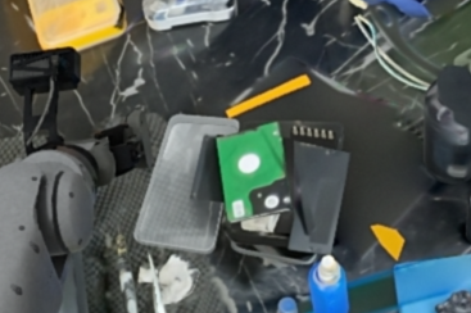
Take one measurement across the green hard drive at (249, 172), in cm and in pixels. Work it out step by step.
True span ≈ 6.9 cm
Edge pixels: (222, 177), (286, 167)
Span in pixels = sqrt((286 - 222)^2 + (177 - 167)^2) = 65 px
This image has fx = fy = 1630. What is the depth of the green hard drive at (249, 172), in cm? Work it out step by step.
Distance from the camera = focal length * true span / span in pixels = 1630 * 6.9 / 65 = 173.0 cm
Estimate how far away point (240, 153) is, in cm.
174.6
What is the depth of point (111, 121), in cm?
183.5
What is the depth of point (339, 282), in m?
1.634
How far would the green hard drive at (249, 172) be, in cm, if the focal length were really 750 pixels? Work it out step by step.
Distance from the camera = focal length * true span / span in pixels = 750 * 6.9 / 65 = 79.6 cm
